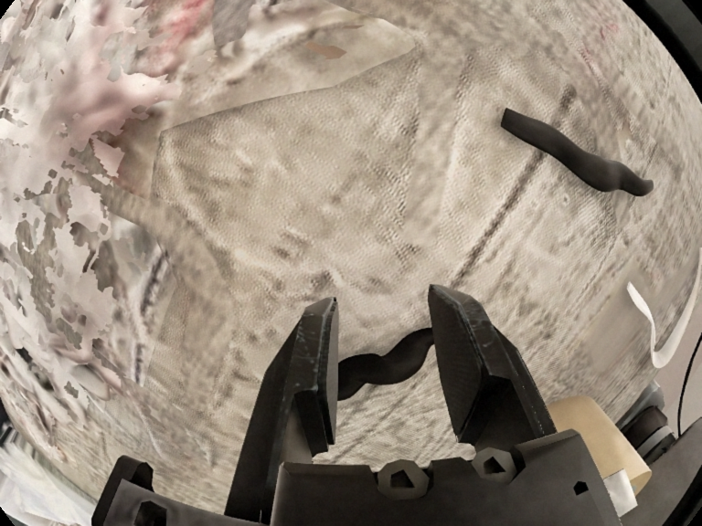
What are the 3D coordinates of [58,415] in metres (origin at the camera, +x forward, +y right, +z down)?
(0.144, -0.264, 0.138)

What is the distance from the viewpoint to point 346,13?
0.082 meters

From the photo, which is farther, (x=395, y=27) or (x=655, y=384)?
(x=655, y=384)

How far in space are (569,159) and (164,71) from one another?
0.565ft

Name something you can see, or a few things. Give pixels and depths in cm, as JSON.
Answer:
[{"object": "black strip", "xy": [594, 164], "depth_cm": 9.1}, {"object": "white strip", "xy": [657, 359], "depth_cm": 12.6}]

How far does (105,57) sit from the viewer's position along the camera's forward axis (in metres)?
0.081

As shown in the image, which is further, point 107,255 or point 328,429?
point 107,255

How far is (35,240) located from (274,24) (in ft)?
0.617

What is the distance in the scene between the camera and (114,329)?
0.404 ft

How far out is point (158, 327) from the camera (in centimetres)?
12.2

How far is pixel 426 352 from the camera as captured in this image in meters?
0.120

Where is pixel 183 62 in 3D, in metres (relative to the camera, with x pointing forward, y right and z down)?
(0.086, -0.068, -0.081)

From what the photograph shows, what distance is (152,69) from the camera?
86mm

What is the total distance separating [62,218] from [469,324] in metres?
0.194

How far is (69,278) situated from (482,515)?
174 mm

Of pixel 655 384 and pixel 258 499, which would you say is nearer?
pixel 258 499

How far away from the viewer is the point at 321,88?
92 mm

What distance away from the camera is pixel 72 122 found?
0.078 m
